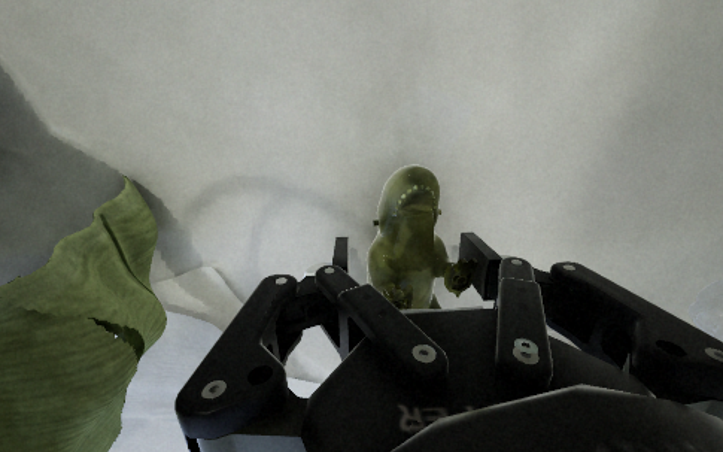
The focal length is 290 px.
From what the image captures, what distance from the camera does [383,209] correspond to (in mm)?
139

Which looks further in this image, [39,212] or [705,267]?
[705,267]

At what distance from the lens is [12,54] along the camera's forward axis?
4.95 inches

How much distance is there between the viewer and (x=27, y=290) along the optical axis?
9.1 cm

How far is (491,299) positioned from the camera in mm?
135

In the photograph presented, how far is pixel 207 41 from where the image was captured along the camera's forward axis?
4.98 inches

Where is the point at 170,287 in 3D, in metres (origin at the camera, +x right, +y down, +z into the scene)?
(-0.127, 0.041, 0.197)

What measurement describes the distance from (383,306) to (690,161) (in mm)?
218

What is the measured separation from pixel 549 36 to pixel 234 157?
0.532 ft

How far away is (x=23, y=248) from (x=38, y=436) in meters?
0.143

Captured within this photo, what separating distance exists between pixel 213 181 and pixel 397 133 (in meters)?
0.103

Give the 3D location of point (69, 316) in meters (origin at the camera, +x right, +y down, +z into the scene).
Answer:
(-0.095, 0.030, 0.097)

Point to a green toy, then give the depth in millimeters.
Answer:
(401, 223), 136 millimeters

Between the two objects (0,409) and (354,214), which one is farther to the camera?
(354,214)

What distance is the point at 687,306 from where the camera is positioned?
0.249m

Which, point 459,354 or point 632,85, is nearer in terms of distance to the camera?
point 459,354

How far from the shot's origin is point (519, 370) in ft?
0.213

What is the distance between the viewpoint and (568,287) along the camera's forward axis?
114 millimetres
